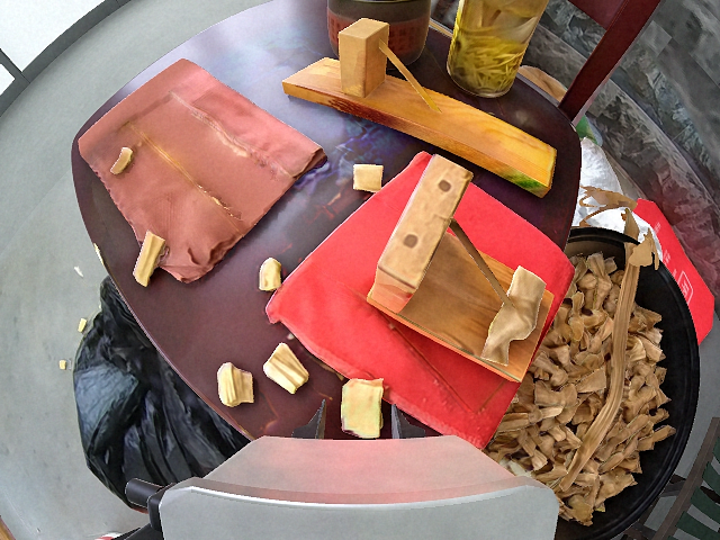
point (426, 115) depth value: 226 millimetres
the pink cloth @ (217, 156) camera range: 230 millimetres
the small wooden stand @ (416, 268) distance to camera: 120 millimetres
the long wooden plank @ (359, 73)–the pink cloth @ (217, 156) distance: 126 millimetres
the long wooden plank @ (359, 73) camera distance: 210 millimetres
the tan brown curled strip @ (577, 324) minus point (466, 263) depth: 91 millimetres
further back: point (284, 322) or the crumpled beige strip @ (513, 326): point (284, 322)
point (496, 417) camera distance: 180 millimetres
